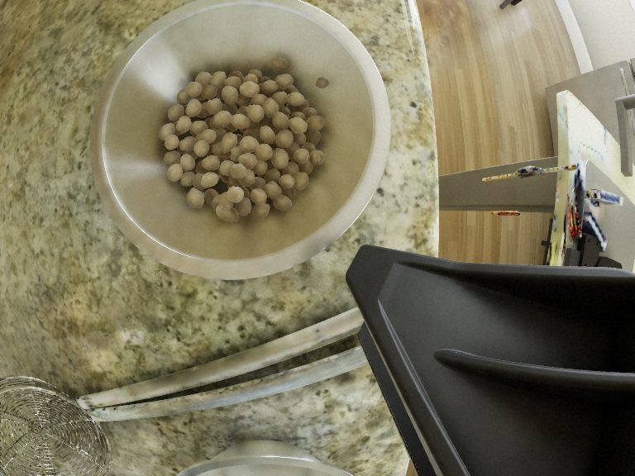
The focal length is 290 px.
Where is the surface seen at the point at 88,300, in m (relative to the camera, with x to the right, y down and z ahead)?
(-0.154, 0.042, 0.146)

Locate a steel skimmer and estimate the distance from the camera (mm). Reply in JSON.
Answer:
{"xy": [250, 359], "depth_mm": 155}

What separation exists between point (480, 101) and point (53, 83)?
1.582 meters

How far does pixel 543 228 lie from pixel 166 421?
73.54 inches

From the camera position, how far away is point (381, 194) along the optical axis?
173 mm

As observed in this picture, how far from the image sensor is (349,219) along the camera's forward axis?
0.120 metres

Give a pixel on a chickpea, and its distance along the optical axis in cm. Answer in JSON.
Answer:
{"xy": [178, 173], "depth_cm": 13.4}

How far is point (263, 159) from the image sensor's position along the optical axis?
140 mm

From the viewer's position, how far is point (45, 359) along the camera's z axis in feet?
0.458

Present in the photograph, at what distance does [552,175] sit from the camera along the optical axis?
1.306 ft

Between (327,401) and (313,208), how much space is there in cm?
13.8

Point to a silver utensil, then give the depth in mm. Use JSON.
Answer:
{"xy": [296, 378], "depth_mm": 159}

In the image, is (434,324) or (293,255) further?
(293,255)

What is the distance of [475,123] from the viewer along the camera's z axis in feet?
3.863

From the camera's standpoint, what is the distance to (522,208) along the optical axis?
49.2 cm

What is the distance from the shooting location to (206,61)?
12.9 centimetres

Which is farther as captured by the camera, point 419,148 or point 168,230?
point 419,148

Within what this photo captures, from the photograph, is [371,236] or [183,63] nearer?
[183,63]

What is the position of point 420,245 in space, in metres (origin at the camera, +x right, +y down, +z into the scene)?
(0.068, 0.005, 0.181)

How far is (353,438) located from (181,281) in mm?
176
